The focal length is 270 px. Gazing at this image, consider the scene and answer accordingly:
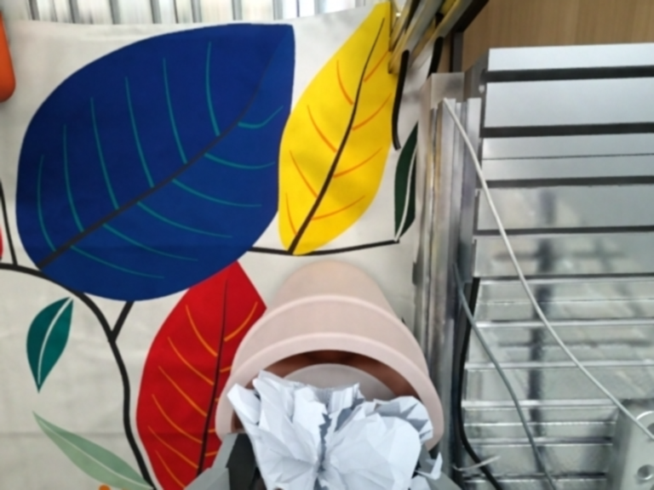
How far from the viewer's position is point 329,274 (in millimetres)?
237

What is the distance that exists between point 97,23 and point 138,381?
0.391 m

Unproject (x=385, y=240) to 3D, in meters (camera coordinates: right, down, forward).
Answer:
(0.065, -0.005, 0.300)

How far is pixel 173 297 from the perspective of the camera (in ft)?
1.031

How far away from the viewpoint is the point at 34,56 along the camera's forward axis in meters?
0.272

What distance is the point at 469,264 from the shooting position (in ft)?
0.747

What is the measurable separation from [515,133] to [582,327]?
178mm

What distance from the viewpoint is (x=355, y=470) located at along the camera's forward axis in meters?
0.098

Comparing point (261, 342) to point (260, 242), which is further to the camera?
point (260, 242)

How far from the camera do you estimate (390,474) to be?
0.298 feet

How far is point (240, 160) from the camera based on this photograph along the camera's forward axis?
0.287 meters

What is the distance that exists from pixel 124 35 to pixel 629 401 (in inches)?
23.30

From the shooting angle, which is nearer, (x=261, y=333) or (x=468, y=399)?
(x=261, y=333)

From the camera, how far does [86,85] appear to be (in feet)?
0.901

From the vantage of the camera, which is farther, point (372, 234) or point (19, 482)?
point (19, 482)

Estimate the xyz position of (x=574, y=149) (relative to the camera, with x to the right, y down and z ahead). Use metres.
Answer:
(0.194, -0.075, 0.212)

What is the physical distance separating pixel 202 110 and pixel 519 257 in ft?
1.083
